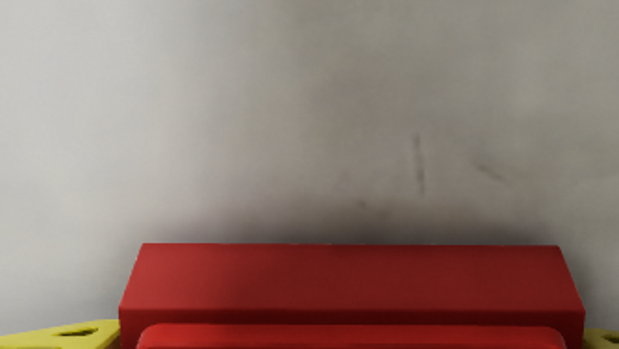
- depth of the spot at pixel (x=384, y=19)
- 147 mm
- For this image, determine the depth of the spot at pixel (x=184, y=41).
- 149 mm
- Can you tell how far the spot at pixel (x=63, y=164) is from the camera?
- 156 mm
- From where this photo was taken, how far away is the spot at pixel (x=575, y=166)?
- 154 mm
